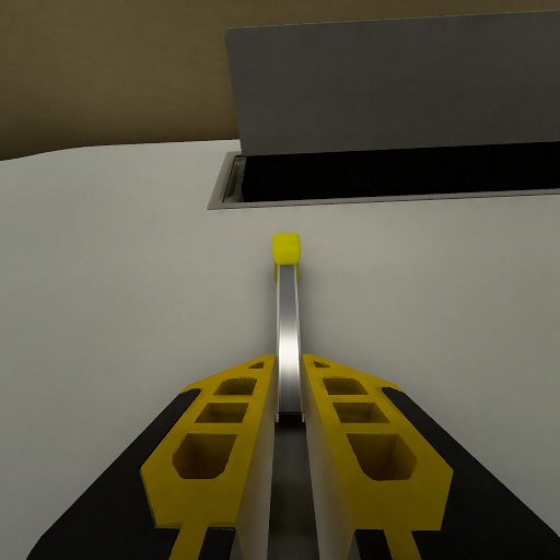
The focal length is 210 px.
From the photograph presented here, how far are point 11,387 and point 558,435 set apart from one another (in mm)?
243

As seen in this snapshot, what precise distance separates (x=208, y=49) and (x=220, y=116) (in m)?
0.067

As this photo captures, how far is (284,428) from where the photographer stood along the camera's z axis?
3.41 inches

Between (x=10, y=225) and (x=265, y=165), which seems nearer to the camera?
(x=10, y=225)

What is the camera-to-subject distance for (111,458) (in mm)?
82

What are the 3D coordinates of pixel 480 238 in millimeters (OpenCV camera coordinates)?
(151, -31, 155)

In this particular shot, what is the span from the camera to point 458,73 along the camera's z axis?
0.713 ft

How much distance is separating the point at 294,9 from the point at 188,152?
20.2cm

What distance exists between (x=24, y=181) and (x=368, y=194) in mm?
444

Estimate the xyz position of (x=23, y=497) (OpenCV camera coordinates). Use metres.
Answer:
(-0.095, 0.081, 0.076)

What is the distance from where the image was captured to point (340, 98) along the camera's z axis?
0.753ft

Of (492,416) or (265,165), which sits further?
(265,165)

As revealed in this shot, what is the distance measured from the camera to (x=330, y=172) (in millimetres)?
289

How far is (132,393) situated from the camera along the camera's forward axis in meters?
0.097

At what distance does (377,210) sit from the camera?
18.3cm

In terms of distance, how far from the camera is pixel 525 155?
279mm

